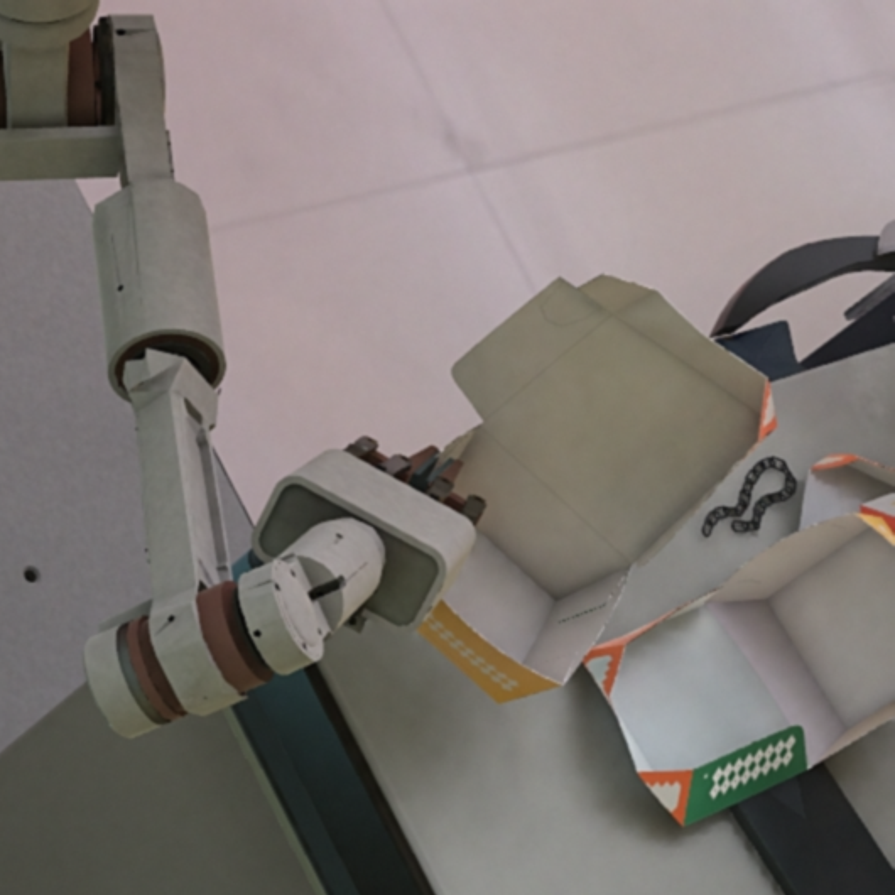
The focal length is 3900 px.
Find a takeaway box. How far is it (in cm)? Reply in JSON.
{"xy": [721, 711], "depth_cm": 208.7}
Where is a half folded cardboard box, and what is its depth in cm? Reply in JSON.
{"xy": [564, 402], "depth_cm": 192.7}
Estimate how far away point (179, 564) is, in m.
1.64
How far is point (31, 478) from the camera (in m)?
2.49
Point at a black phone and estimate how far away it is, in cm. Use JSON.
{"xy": [802, 833], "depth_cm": 208.1}
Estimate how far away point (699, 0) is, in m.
3.71
